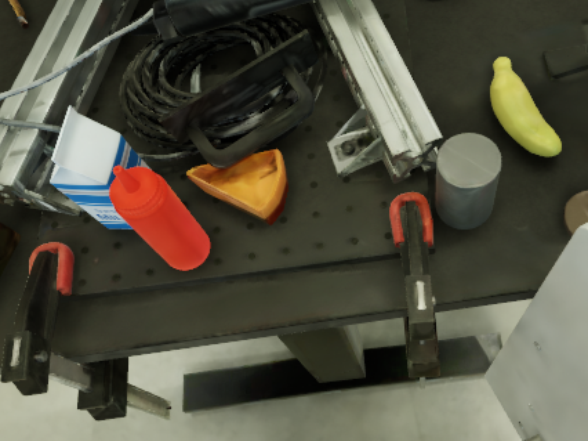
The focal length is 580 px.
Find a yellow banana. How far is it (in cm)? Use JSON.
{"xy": [526, 115], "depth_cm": 43.7}
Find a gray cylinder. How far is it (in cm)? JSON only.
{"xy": [468, 198], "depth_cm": 39.0}
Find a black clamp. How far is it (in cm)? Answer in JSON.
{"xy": [98, 390], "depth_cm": 45.2}
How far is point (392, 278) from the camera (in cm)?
42.6
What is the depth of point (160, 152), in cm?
46.8
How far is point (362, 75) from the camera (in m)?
0.432
